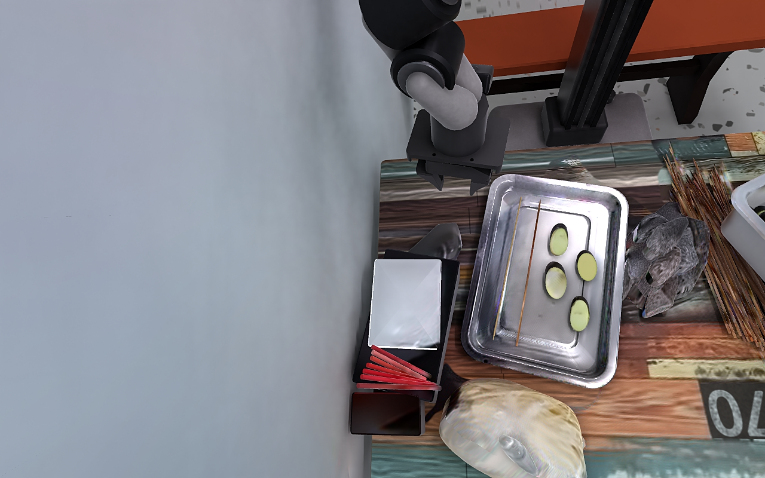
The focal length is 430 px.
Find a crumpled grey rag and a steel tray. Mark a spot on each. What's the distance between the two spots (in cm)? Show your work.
Crumpled grey rag: pixel (668, 248), depth: about 60.2 cm
Steel tray: pixel (587, 359), depth: about 59.8 cm
Difference in the image plane: about 19.4 cm
Depth difference = 60.2 - 59.8 = 0.4 cm
Total distance = sqrt(difference in the image plane^2 + depth difference^2) = sqrt(19.4^2 + 0.4^2) = 19.4 cm
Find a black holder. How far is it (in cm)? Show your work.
Position in the image: (392, 414)
Edges: (350, 411), (424, 413)
Size in the image = sqrt((424 - 350)^2 + (413 - 411)^2) = 74 px
Physical size: about 10.1 cm
Distance from the camera = focal length * physical size / size in the image = 430 * 10.1 / 74 = 58.7 cm
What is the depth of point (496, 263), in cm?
67.4
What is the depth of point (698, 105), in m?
1.394
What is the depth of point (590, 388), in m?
0.575
